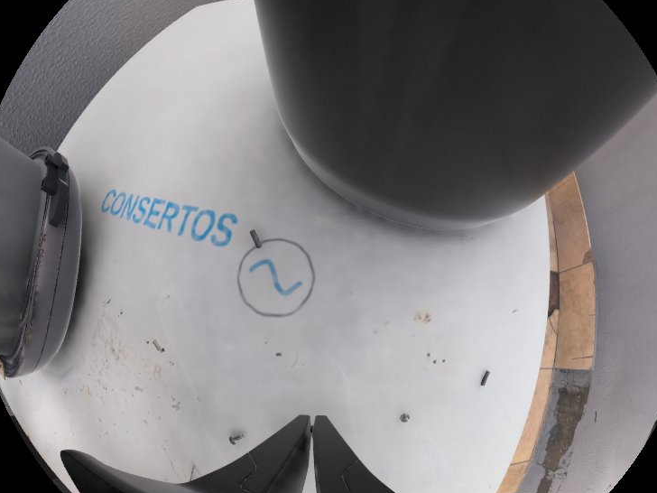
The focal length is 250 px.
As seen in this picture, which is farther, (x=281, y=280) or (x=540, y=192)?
(x=281, y=280)

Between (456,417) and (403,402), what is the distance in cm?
3.5

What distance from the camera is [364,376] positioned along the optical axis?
0.378 ft

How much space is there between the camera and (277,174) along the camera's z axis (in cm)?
15.2

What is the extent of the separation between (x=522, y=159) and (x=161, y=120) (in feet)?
0.855

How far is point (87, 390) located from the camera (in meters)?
0.105

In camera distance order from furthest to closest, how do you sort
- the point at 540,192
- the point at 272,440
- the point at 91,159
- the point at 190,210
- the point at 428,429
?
1. the point at 91,159
2. the point at 190,210
3. the point at 428,429
4. the point at 540,192
5. the point at 272,440

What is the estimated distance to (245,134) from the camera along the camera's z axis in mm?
164

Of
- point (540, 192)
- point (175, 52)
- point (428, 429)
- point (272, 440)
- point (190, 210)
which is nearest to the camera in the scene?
point (272, 440)

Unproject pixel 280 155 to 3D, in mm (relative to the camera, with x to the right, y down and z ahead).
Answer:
(-32, -60, 157)

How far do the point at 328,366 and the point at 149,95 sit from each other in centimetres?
31.2

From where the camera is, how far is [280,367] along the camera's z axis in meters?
0.117

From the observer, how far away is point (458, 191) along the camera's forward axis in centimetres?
8.6

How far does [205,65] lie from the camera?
0.203 meters

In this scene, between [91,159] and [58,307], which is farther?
[91,159]

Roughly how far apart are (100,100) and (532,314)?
1.730 feet

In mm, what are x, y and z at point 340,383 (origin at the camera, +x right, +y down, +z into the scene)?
(6, 69, 114)

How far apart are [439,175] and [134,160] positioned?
0.227 meters

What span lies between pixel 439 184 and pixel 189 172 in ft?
0.524

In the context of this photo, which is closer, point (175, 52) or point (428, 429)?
point (428, 429)

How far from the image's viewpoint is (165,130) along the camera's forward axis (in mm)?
172

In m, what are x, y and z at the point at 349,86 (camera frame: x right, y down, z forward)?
(0.006, -0.047, 0.064)

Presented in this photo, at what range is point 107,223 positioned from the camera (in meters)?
0.146
